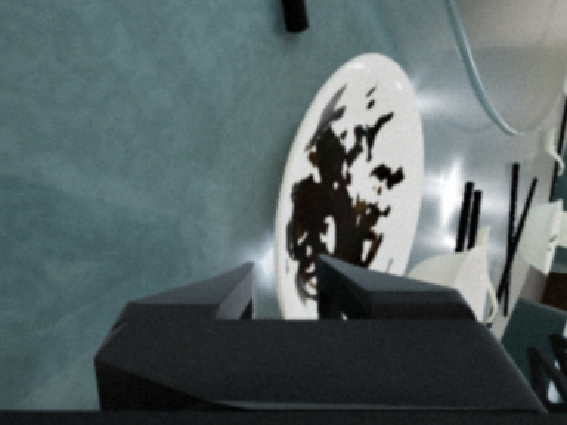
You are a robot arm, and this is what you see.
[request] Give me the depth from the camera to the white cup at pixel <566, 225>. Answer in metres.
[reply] 0.776 m
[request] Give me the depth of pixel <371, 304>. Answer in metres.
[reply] 0.086 m
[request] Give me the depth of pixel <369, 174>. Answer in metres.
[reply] 0.256 m
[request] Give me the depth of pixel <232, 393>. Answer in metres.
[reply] 0.074 m
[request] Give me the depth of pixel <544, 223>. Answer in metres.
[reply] 0.685 m
